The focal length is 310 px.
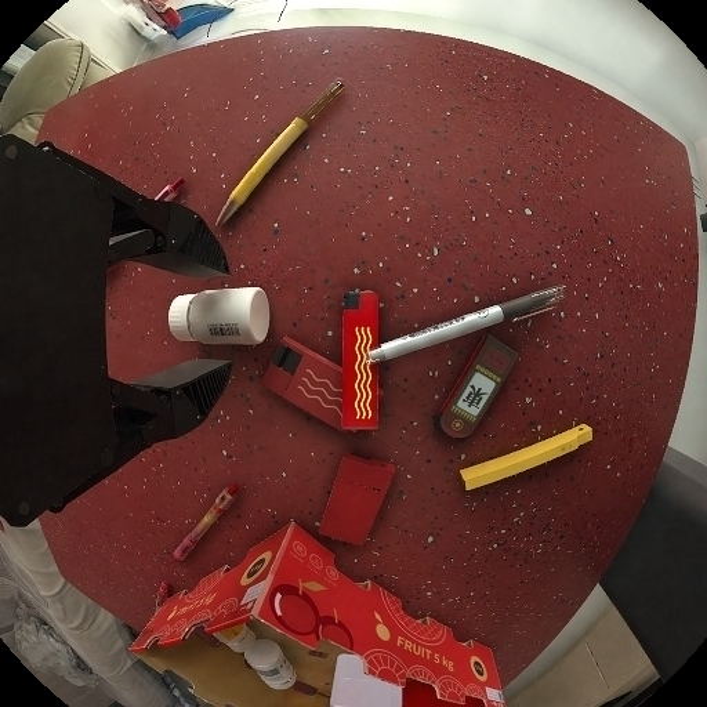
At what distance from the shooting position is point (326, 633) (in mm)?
135

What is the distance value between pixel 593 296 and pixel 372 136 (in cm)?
18.9

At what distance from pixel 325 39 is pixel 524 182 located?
0.195 meters

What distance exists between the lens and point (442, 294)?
7.21 inches

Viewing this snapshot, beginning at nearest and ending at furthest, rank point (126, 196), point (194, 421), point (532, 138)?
point (126, 196)
point (194, 421)
point (532, 138)

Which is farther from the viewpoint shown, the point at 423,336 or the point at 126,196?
the point at 423,336

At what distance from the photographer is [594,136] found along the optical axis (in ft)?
0.500

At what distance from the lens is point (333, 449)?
202 mm

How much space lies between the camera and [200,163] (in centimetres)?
18.5

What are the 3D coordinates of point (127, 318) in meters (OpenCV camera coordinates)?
(-0.182, -0.028, 0.206)

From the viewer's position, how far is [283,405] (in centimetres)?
20.1

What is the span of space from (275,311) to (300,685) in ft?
1.624

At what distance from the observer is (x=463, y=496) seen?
7.85 inches

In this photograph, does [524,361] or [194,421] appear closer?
[194,421]

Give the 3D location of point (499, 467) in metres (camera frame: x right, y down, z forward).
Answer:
(0.095, 0.075, 0.180)

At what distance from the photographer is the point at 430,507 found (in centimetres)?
20.2

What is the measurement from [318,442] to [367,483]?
43 mm
